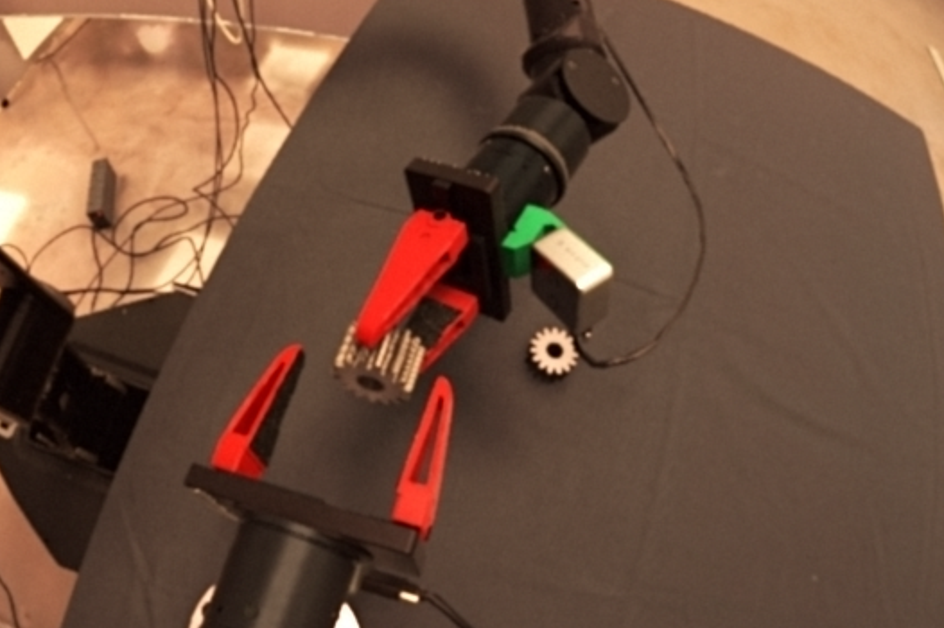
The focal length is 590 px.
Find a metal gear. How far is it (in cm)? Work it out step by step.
Position in the image: (375, 374)
Opposite edges: (339, 348), (418, 374)
Span in the image = sqrt((418 - 339)**2 + (374 - 348)**2) = 83 px
Physical span ~ 4.1 cm
Distance from the camera = focal length * physical span / span in the image = 590 * 4.1 / 83 = 29.1 cm
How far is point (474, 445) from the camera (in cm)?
48.1
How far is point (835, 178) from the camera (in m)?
0.611
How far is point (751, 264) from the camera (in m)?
0.554
